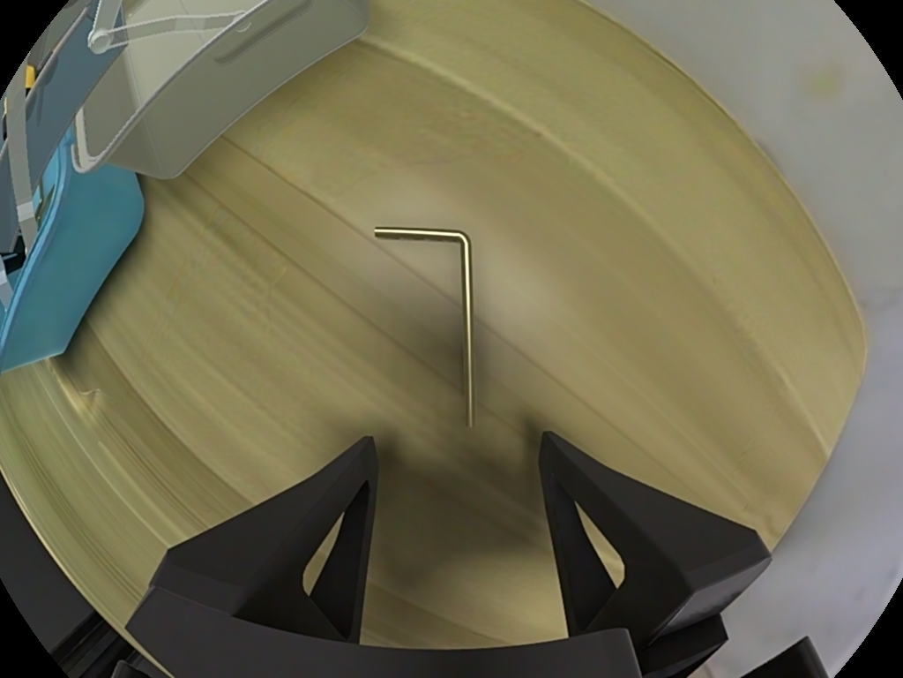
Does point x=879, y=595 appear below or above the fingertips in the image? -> In the image, point x=879, y=595 is below the fingertips.
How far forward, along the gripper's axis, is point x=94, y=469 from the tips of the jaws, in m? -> 0.012 m in the pointing direction.
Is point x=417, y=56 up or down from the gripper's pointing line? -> Shift up.
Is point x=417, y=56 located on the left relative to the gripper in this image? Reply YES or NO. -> YES
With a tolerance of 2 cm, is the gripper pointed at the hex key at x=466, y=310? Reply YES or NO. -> NO
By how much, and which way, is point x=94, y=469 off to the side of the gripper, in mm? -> Best guess: 259 mm left.
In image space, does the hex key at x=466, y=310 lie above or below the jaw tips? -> In the picture, the hex key at x=466, y=310 is above the jaw tips.
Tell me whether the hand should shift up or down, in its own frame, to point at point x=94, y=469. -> It's down in the gripper's frame.
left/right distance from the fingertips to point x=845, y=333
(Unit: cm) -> That's 29.9 cm right.
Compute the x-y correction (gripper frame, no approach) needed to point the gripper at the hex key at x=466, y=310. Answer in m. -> You'd move 0.004 m right and 0.032 m up.
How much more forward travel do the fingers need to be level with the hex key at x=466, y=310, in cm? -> 4.4 cm in the pointing direction.
